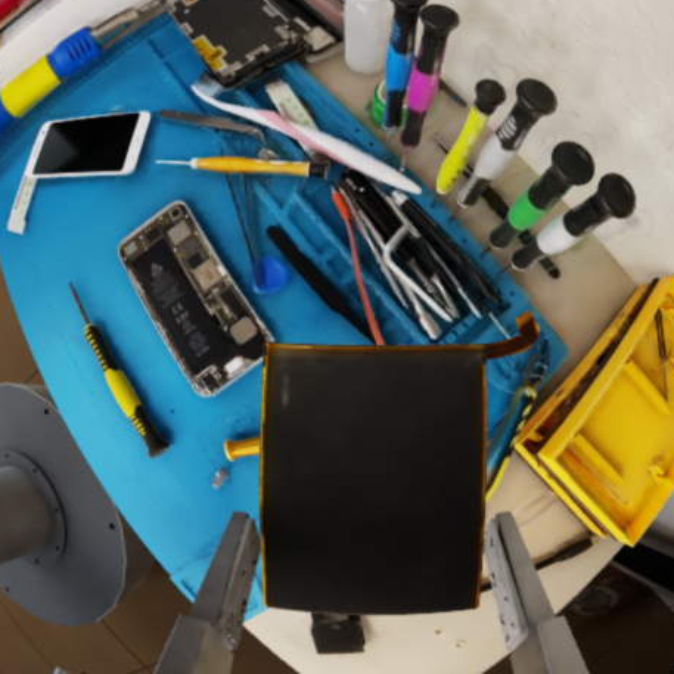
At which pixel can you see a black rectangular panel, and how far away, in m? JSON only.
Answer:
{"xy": [376, 457], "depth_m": 0.118}

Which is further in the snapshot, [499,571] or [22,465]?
[22,465]

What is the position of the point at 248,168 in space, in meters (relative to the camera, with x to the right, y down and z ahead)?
(-0.059, -0.106, 0.247)

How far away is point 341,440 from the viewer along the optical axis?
0.12 meters

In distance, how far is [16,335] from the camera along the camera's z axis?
3.420 ft

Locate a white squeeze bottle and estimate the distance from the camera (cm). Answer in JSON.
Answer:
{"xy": [369, 40], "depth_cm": 23.5}

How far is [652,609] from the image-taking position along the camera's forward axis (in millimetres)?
871

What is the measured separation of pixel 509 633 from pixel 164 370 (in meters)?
0.23

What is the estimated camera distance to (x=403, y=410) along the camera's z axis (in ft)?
0.39

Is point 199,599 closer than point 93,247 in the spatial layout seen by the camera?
Yes

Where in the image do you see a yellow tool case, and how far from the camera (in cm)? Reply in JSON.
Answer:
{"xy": [600, 444], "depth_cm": 21.3}

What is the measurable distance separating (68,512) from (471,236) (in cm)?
84.5

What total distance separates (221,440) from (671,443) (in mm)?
293

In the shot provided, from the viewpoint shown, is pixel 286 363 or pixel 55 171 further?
pixel 55 171

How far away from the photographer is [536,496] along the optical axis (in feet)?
0.78

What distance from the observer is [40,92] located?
0.862ft

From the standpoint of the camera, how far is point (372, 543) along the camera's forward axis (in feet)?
0.38

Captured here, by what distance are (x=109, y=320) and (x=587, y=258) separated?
0.34 meters

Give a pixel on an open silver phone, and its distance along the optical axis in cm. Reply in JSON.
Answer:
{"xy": [216, 331], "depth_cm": 24.8}

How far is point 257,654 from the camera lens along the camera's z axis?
923mm

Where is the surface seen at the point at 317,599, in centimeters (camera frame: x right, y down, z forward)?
(-0.8, 8.3, 11.3)
